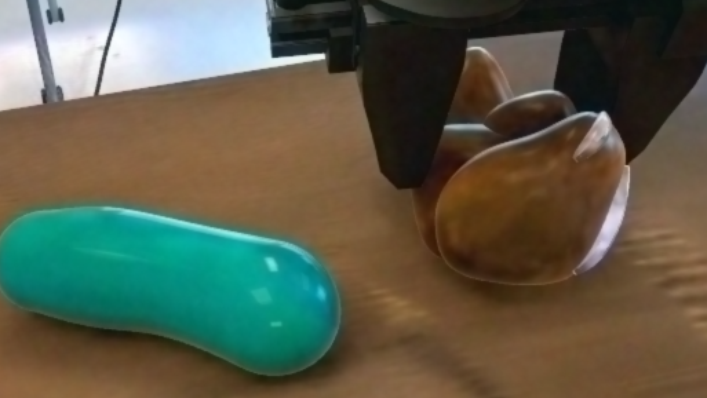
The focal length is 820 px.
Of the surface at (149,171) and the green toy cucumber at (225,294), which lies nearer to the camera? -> The green toy cucumber at (225,294).
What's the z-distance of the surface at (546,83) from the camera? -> 0.274m.
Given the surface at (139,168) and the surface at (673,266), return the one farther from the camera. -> The surface at (139,168).
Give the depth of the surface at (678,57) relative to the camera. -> 0.162m.
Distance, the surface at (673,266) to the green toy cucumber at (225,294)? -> 0.099m.
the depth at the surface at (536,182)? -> 0.154m.
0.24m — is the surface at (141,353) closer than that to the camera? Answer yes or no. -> Yes.
